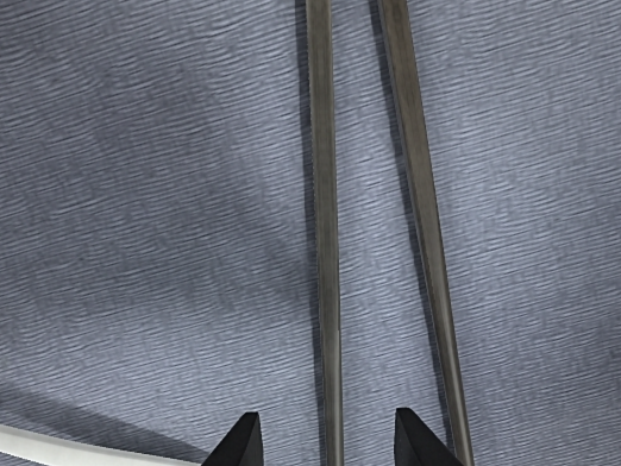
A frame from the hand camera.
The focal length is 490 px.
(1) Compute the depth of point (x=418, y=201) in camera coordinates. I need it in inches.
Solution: It's about 5.1 in away.
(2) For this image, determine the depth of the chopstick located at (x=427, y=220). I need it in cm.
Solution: Roughly 12.9 cm.
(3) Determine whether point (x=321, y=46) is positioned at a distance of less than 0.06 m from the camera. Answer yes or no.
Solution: no
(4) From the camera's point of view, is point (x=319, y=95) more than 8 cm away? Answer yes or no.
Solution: yes
